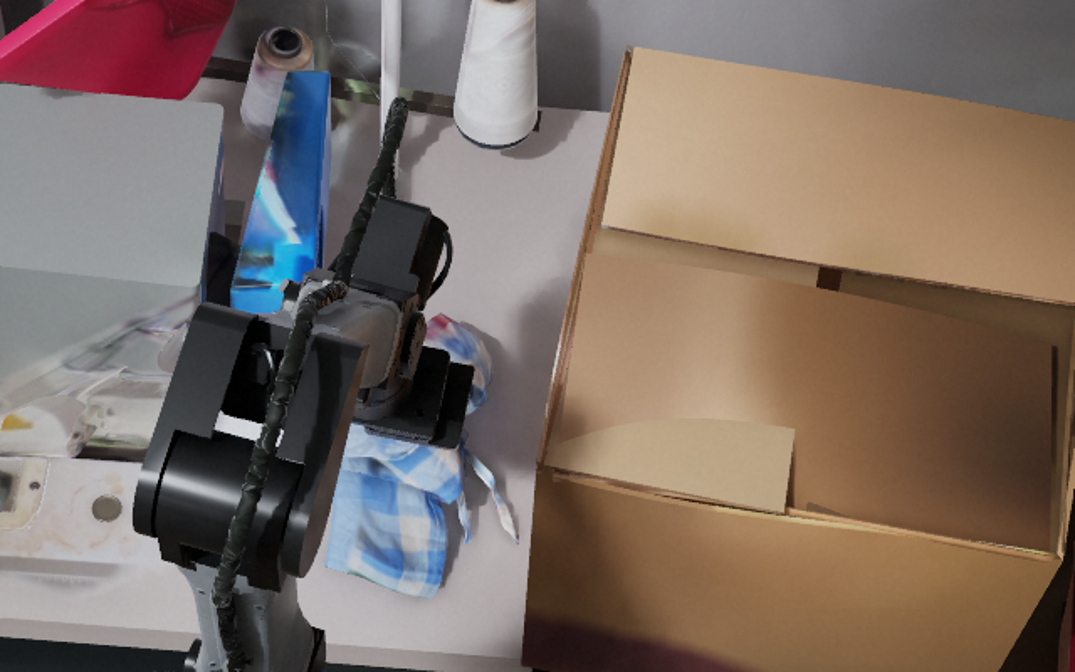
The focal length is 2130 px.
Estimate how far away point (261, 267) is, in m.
1.631
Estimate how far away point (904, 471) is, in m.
1.377
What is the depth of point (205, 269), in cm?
163.7
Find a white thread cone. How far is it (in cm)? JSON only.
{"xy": [499, 68], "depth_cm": 177.7}
